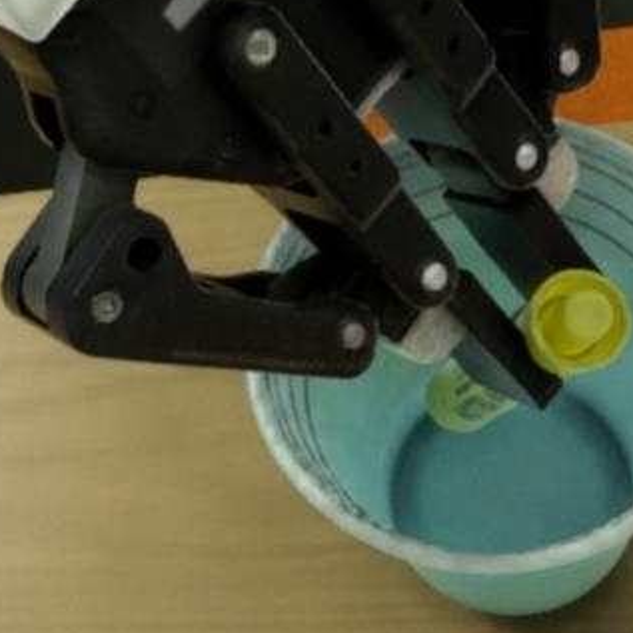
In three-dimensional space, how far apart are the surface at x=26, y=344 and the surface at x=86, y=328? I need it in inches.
Around 8.7in
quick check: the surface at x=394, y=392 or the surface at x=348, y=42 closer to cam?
The surface at x=348, y=42
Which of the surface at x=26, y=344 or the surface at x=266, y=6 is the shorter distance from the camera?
The surface at x=266, y=6
